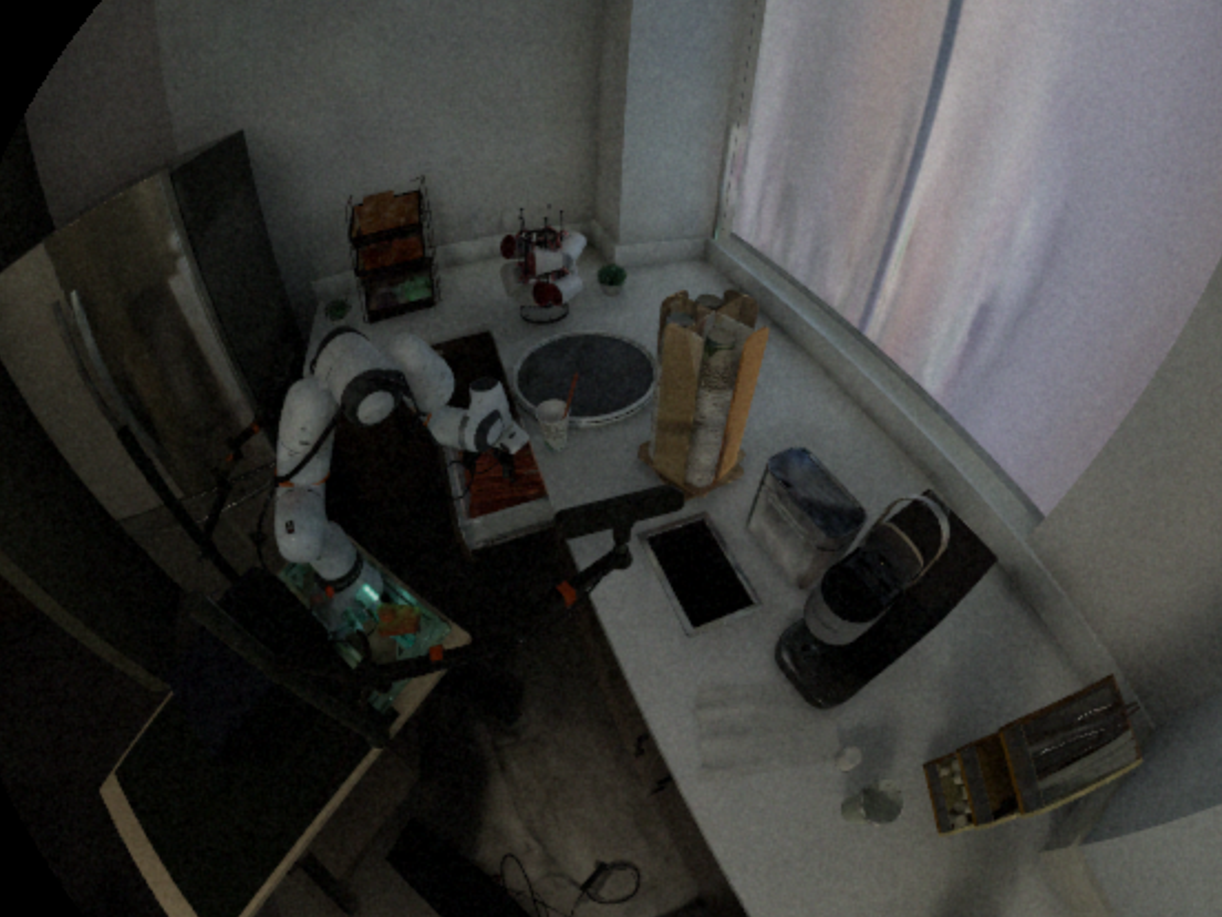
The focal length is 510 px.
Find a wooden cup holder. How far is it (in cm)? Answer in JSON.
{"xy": [749, 364], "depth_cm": 102.1}
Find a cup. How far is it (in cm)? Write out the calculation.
Location: (718, 351)
Edge pixels: (715, 393), (724, 328)
Size in pixels = √((724 - 715)² + (393 - 328)²) = 66 px
Physical size ≈ 13.6 cm
Distance = focal length × physical size / size in pixels = 510 × 13.6 / 66 = 105.1 cm
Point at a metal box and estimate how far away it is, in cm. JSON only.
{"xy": [813, 499], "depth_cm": 101.5}
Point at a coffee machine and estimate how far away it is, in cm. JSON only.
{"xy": [924, 548], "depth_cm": 81.8}
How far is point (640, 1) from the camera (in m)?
1.269
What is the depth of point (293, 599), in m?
0.894
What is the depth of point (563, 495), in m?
1.245
